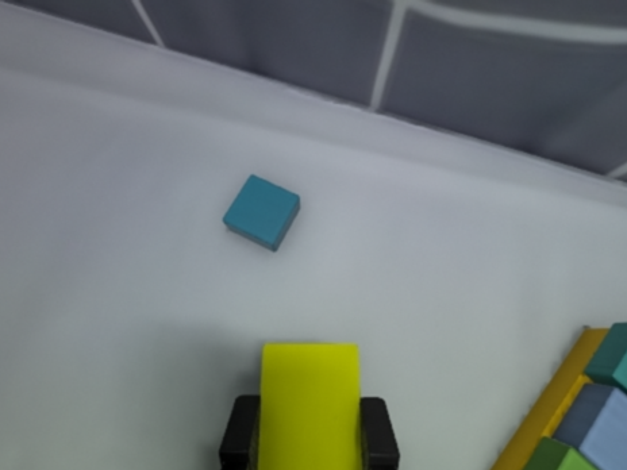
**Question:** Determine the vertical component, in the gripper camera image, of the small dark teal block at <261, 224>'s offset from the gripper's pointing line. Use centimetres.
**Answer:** 3.6 cm up.

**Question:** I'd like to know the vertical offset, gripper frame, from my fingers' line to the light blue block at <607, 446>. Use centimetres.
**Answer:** 2.8 cm down.

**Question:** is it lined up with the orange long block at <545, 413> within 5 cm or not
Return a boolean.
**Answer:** False

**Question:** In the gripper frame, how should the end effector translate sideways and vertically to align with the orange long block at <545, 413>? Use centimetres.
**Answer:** 10.3 cm to the right, then 3.5 cm down.

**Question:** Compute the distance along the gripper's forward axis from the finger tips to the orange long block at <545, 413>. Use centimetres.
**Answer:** 3.2 cm.

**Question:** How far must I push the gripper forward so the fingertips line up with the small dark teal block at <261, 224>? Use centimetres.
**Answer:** 8.2 cm.

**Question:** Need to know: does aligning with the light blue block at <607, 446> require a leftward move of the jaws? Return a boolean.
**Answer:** False

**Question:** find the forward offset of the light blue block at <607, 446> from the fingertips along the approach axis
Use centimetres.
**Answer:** 1.3 cm.

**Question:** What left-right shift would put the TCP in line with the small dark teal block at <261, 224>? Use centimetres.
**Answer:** 2.6 cm to the left.

